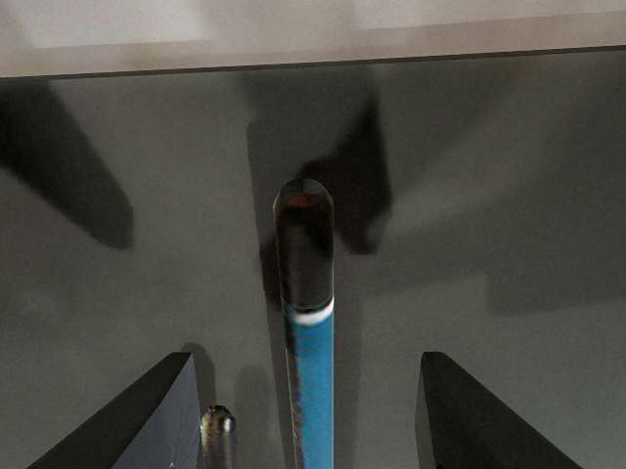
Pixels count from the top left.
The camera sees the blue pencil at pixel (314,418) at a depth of 10 cm.
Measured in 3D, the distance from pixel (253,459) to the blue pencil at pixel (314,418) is 3 cm.
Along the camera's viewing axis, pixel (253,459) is 13 cm out.
